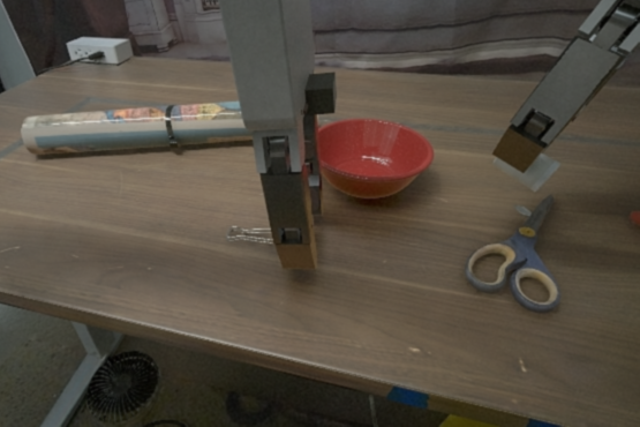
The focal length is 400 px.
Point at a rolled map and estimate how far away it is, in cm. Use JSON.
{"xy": [45, 135], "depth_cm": 60.7}
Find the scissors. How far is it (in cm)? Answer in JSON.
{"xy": [519, 254], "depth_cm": 41.7}
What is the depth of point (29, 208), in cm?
52.9
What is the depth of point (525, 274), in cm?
40.2
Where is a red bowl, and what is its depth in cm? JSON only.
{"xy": [346, 164], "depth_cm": 58.9}
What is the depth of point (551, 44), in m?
0.81
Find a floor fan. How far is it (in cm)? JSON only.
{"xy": [111, 402], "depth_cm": 111.4}
